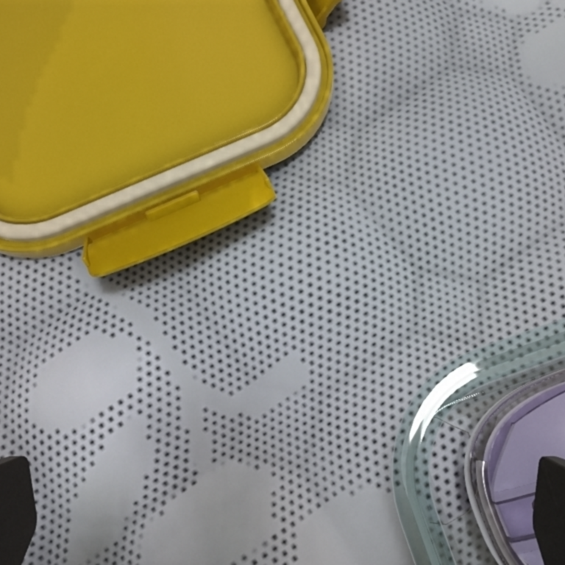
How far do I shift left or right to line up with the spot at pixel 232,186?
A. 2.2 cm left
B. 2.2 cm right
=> A. 2.2 cm left
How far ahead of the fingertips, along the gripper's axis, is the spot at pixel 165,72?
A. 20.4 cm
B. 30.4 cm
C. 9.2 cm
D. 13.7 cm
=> D. 13.7 cm
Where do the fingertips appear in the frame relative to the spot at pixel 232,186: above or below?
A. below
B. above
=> A. below
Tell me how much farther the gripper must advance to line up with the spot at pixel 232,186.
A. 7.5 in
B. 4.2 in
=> B. 4.2 in
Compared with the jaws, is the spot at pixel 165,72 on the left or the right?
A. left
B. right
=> A. left
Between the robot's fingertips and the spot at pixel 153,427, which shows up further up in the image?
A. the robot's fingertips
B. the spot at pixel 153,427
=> B. the spot at pixel 153,427
